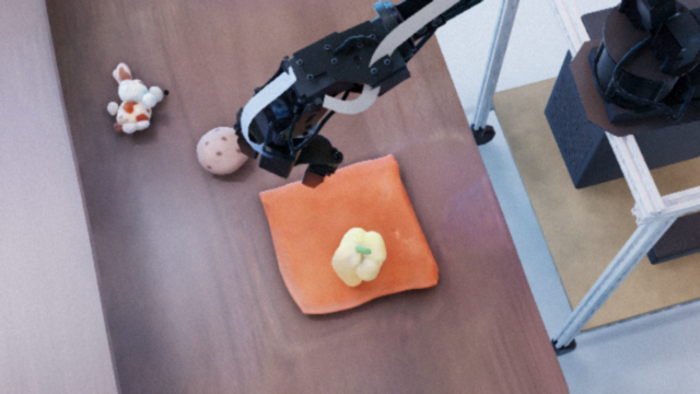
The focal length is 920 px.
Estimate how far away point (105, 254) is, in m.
0.951
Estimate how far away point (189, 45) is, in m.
1.048
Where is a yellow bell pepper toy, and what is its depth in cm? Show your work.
Pixel: (356, 248)
Edges: (339, 247), (379, 267)
Apparent size = √((379 − 339)² + (267 − 247)²) = 45 px
Actual size ≈ 4.3 cm
Distance = focal length × actual size / apparent size = 920 × 4.3 / 45 = 87.9 cm
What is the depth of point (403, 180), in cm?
98.0
